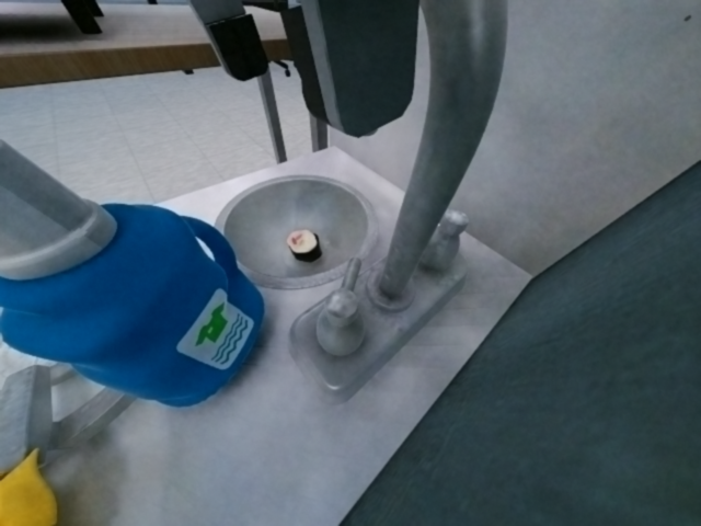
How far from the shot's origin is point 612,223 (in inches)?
5.18

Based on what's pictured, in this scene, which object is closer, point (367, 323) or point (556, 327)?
point (556, 327)

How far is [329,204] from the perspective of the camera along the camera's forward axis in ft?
0.878

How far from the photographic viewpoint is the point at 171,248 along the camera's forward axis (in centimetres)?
7.1

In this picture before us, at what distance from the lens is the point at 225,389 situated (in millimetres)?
125

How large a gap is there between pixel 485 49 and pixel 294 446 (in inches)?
6.82

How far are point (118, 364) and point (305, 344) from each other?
0.079 metres

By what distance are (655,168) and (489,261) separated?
0.102 meters

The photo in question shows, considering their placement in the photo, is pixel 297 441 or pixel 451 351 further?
pixel 451 351

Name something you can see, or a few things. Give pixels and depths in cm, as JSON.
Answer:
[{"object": "faucet spout", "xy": [458, 32], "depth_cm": 5.2}, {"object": "tap handle", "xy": [335, 320], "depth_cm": 9.5}, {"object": "blue detergent bottle", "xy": [114, 310], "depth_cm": 5.9}]

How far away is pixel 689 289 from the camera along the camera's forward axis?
0.159ft

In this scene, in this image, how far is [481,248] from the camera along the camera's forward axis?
204mm

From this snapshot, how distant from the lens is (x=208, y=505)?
0.098 metres

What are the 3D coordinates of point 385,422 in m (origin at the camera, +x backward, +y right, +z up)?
(-0.120, 0.020, -0.091)

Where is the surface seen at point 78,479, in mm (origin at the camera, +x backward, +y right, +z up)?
(-100, -130, -104)

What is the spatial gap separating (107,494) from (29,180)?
5.66 inches

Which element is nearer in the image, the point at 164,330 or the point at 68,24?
the point at 164,330

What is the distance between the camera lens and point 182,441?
11.0 cm
